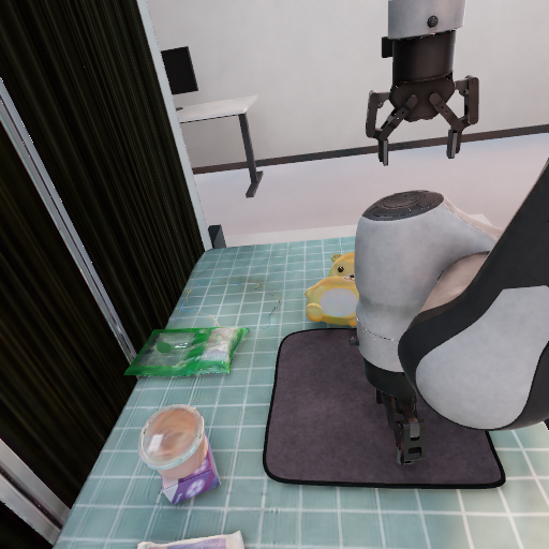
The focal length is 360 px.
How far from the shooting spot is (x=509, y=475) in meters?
0.452

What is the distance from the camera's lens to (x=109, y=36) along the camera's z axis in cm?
105.1

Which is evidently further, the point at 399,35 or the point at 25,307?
the point at 25,307

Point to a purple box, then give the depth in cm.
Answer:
(183, 491), 47.2 cm

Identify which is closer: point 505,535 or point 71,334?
point 505,535

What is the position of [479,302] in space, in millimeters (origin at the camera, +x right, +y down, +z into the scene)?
(121, 17, 215)

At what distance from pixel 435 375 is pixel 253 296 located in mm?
630

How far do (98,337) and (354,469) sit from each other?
734mm

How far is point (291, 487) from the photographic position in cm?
48.0

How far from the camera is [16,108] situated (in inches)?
29.09

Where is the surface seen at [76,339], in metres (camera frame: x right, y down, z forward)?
(-0.464, 0.152, 0.856)

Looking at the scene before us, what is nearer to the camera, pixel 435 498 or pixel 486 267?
pixel 486 267

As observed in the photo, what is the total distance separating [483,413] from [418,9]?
43.0 cm

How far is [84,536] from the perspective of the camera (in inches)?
18.41

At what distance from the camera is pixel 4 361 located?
0.647m

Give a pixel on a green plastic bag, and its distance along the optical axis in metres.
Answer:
(204, 349), 0.690 metres

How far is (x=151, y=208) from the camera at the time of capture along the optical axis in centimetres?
123.6

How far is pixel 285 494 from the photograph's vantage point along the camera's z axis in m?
0.473

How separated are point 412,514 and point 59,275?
81.1 cm
